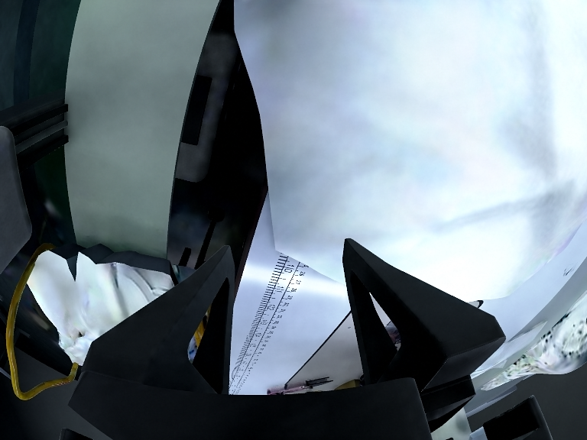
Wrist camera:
point (534, 321) farther than point (224, 407) by:
0.299 m
depth at the pink thread snips located at (280, 389):
0.326 m
point (473, 242) distance from lens:
0.179 m
further back: point (45, 118) or point (527, 98):
point (45, 118)
distance the pink thread snips located at (280, 389) to point (224, 407):
0.365 m
d(point (473, 242), point (527, 98)):
0.123 m
